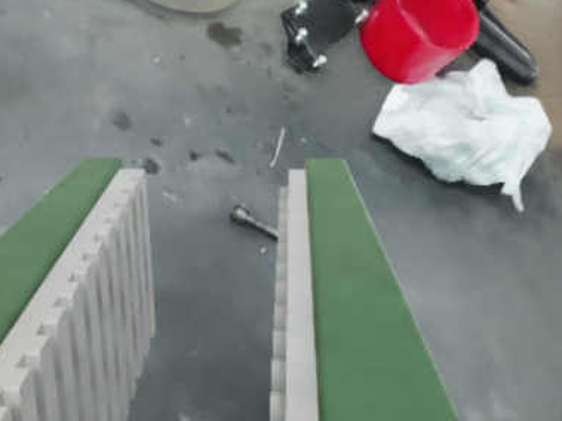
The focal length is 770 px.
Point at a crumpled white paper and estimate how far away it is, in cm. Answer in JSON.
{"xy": [453, 137], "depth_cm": 36.9}
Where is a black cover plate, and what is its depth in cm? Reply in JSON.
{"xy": [312, 22], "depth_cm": 40.0}
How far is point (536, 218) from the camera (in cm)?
42.2
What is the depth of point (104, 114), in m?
0.329
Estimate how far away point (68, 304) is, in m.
0.061
